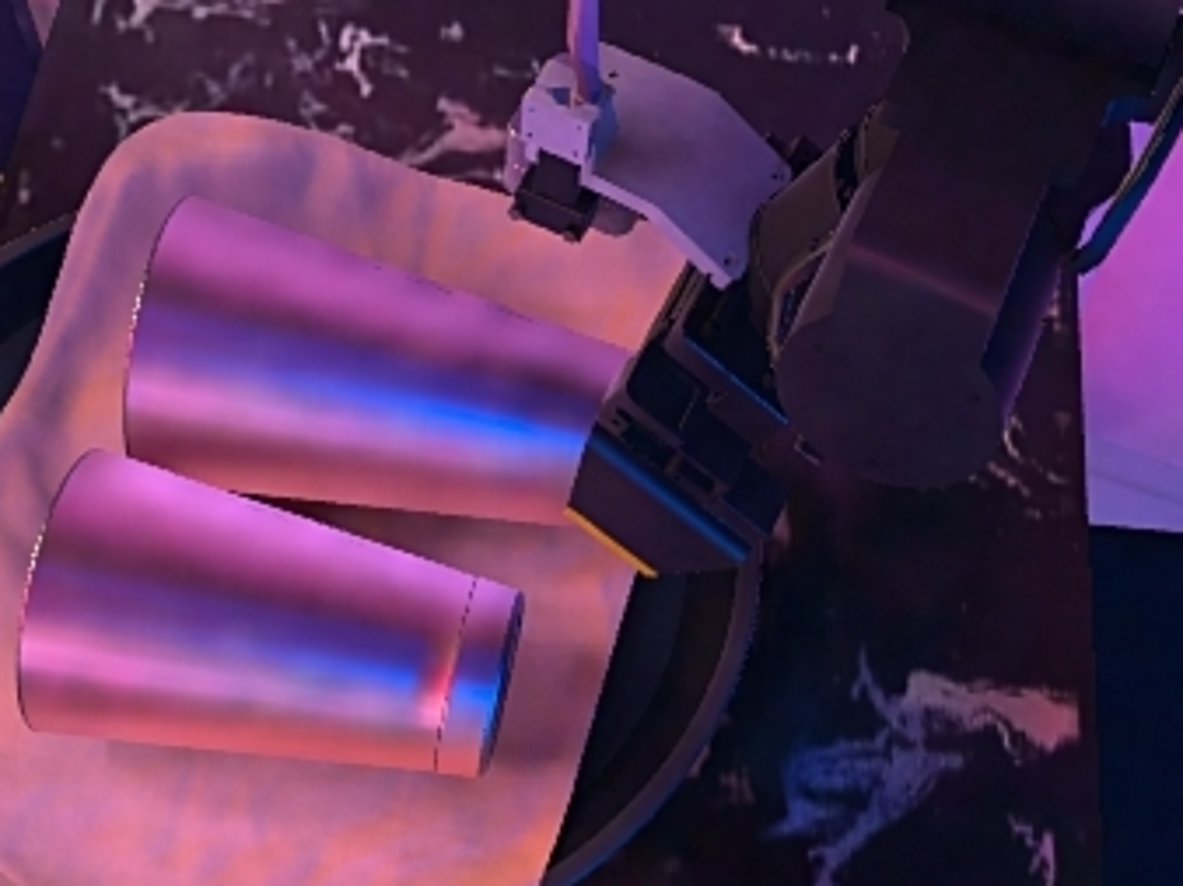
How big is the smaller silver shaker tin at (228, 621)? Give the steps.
Actual size ~ 13.7 cm
Opposite edges: (28, 582), (510, 678)
Size in pixels = sqrt((510 - 28)**2 + (678 - 582)**2) = 491 px
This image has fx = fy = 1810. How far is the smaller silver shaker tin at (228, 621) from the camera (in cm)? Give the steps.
Depth = focal length * actual size / size in pixels = 1810 * 13.7 / 491 = 50.5 cm
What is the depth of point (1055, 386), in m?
0.694
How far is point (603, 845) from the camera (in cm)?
57.2
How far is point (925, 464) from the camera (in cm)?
44.1
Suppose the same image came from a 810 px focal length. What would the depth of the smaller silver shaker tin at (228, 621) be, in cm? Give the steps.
Depth = focal length * actual size / size in pixels = 810 * 13.7 / 491 = 22.6 cm
